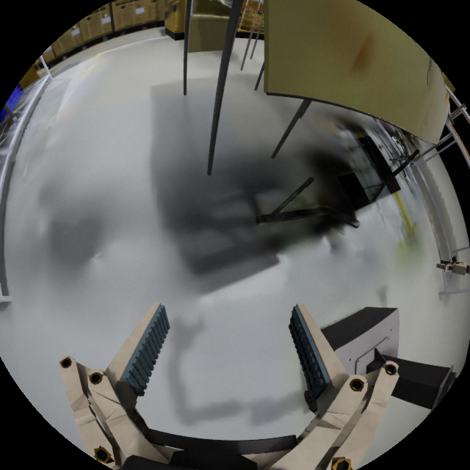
The approach depth from the fingertips to the surface at 333,92 is about 5.5 cm.
The sideways and vertical offset from the gripper's axis to the surface at 333,92 is 9.9 cm to the right and 17.6 cm up.
The distance separating the surface at 362,99 from the fingertips is 25.1 cm.
The left/right displacement of the surface at 280,71 relative to the tool tip is 3.8 cm to the right.
Relative to where the jaws point in the wrist view, the surface at 280,71 is 17.0 cm up.
